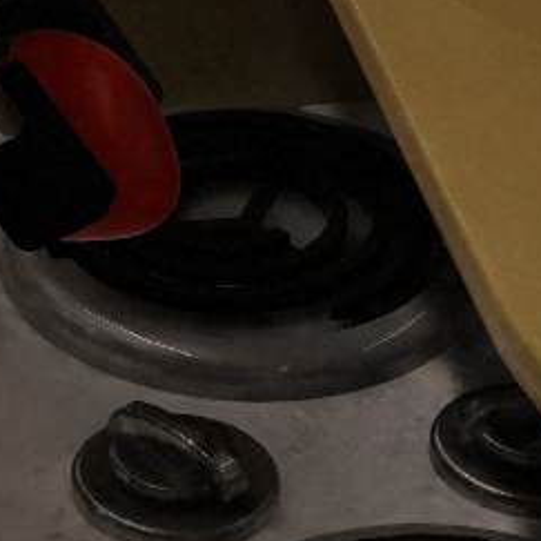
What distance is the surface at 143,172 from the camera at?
Somewhere near 813 millimetres.
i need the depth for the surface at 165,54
1183 millimetres or so.
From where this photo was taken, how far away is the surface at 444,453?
I'd say 1053 millimetres.
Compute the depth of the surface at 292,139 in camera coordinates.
Roughly 1153 millimetres from the viewpoint.
